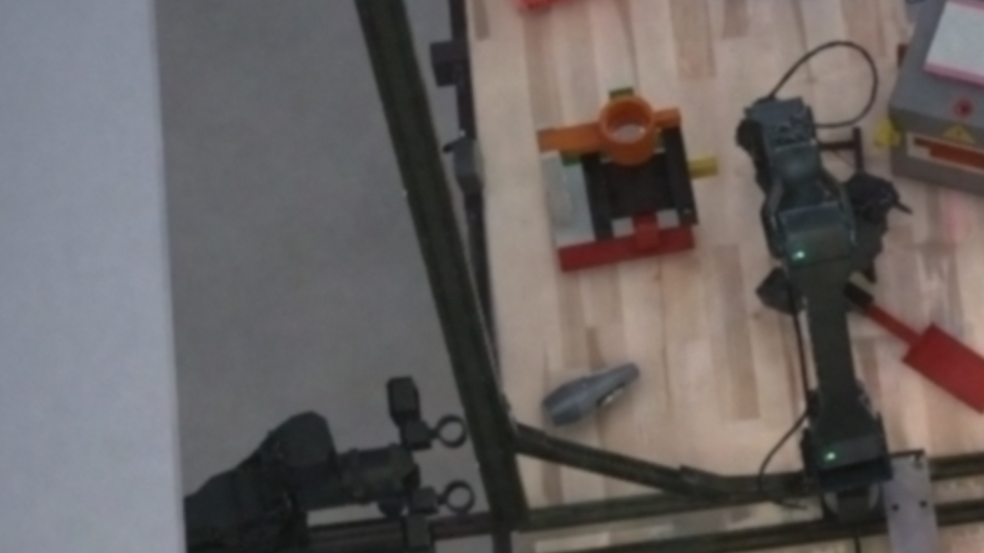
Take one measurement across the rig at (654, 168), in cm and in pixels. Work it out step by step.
Actual span ≈ 18.7 cm
Opposite edges: (547, 188), (715, 158)
Span in pixels = √((715 − 547)² + (188 − 158)²) = 171 px
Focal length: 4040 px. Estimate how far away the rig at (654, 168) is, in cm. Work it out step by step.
Distance = focal length × actual span / span in pixels = 4040 × 18.7 / 171 = 441.8 cm
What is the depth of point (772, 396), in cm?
436.1
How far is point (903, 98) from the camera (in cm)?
433.7
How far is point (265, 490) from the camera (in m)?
4.120
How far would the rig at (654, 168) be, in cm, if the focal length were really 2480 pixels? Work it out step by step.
Distance = focal length × actual span / span in pixels = 2480 × 18.7 / 171 = 271.2 cm
